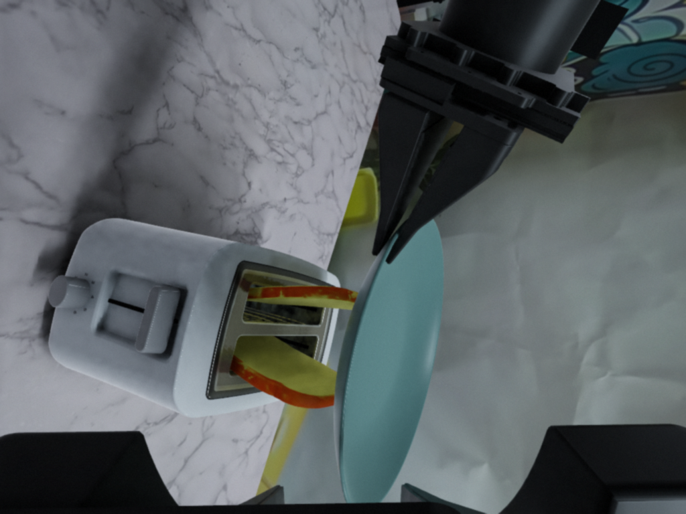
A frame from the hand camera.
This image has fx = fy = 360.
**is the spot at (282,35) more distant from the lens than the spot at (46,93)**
Yep.

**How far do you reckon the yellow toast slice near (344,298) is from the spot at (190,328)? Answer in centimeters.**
Best guess: 11.6 cm.

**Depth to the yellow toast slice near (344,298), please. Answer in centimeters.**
Approximately 28.9 cm.

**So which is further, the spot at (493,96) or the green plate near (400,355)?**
My answer is the green plate near (400,355).

